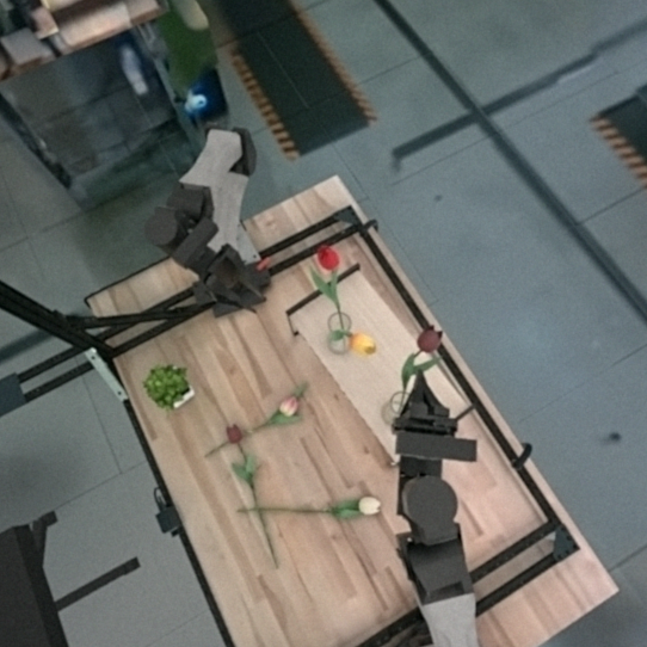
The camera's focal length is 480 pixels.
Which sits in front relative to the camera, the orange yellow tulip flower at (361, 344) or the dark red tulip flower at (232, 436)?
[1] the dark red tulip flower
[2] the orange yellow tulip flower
2

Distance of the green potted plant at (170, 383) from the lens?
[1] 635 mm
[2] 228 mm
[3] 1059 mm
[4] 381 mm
3

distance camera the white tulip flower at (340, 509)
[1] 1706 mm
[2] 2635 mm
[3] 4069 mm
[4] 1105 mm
4

